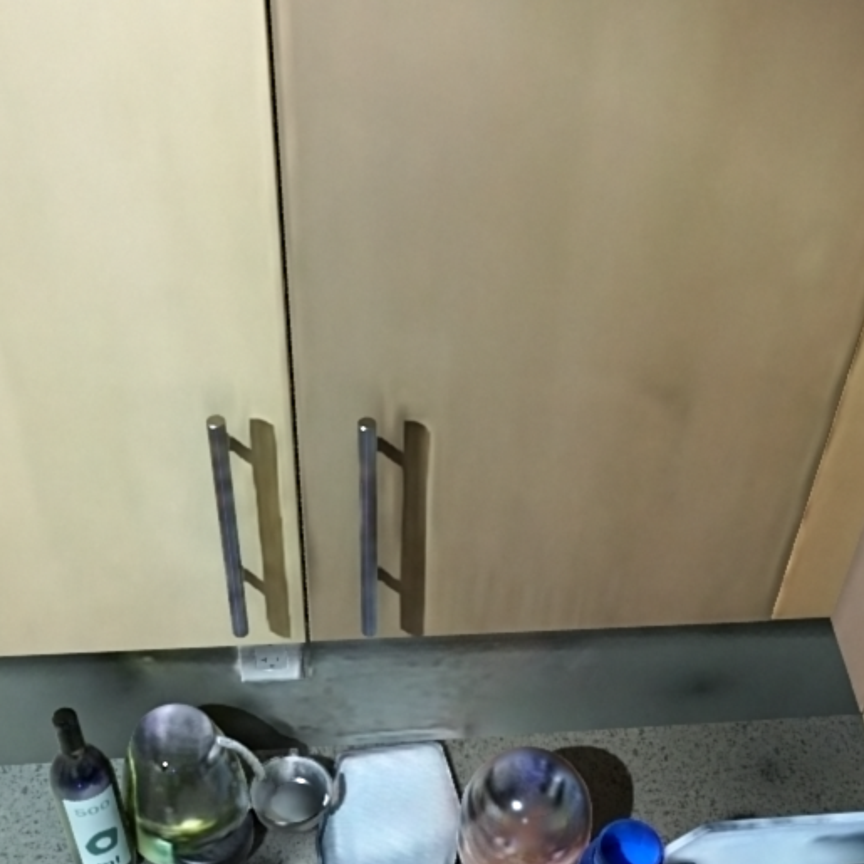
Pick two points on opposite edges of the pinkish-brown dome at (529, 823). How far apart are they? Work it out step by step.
Actual size ≈ 14.7 cm
Edges: (459, 811), (590, 835)
Size in pixels = √((590 - 459)² + (835 - 811)²) = 133 px
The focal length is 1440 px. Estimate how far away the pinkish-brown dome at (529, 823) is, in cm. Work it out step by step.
Distance from the camera = focal length × actual size / size in pixels = 1440 × 14.7 / 133 = 159.2 cm
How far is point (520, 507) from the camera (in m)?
1.02
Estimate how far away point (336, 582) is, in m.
1.06
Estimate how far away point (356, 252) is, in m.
0.84
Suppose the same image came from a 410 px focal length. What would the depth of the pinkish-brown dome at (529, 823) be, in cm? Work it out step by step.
Distance from the camera = focal length × actual size / size in pixels = 410 × 14.7 / 133 = 45.3 cm
